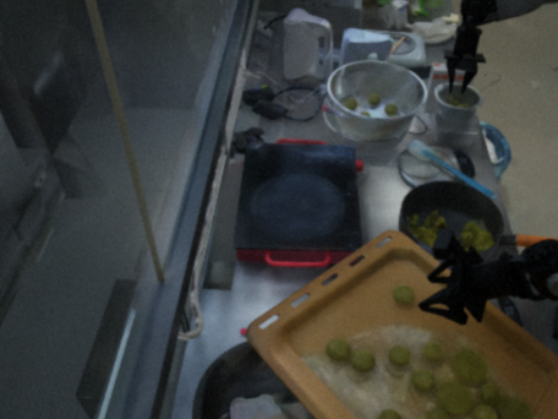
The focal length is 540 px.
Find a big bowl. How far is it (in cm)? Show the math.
Position in the image: (414, 93)
Edges: (326, 84), (415, 114)
Size in the image = √((415 − 326)² + (114 − 84)²) = 94 px
True size ≈ 23.9 cm
Depth = focal length × true size / size in the image = 540 × 23.9 / 94 = 137.3 cm
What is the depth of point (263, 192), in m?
1.234
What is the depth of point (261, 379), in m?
0.987
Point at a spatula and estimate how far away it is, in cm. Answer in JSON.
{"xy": [417, 147], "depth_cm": 141.0}
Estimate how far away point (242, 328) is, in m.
1.052
